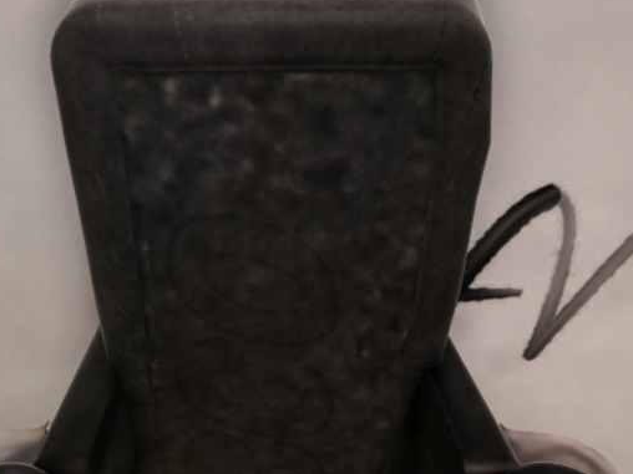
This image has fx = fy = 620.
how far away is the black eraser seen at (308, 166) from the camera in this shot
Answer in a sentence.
I'd say 0.069 m.

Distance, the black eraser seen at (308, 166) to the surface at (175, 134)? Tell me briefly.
About 0.015 m apart.

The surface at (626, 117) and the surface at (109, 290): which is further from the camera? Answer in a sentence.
The more distant is the surface at (626, 117).

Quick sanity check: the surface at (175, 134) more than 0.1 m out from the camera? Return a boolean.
false

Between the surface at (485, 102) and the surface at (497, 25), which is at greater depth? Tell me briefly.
Farther: the surface at (497, 25)

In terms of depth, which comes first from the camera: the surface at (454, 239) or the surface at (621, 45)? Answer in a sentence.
The surface at (454, 239) is the nearer one.

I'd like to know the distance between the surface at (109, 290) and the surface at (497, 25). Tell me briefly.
0.066 m

